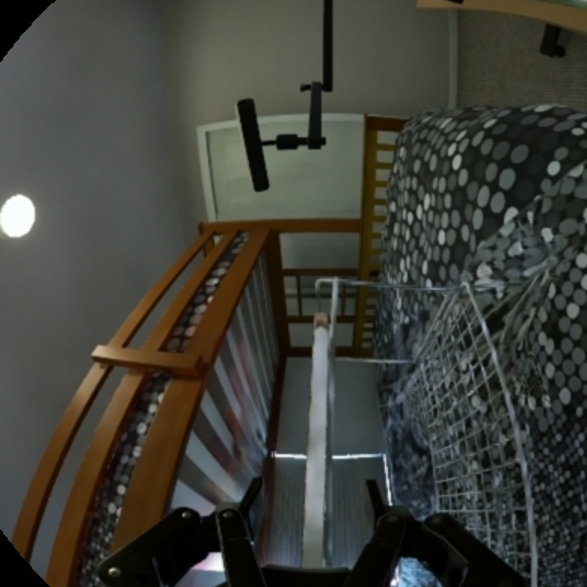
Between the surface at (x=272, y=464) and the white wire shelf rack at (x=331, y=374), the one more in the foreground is the white wire shelf rack at (x=331, y=374).
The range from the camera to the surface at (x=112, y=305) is 152.9 centimetres.
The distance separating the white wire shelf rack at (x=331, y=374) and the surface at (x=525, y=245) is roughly 38.4 centimetres.
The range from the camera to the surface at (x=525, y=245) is 33.1 centimetres.
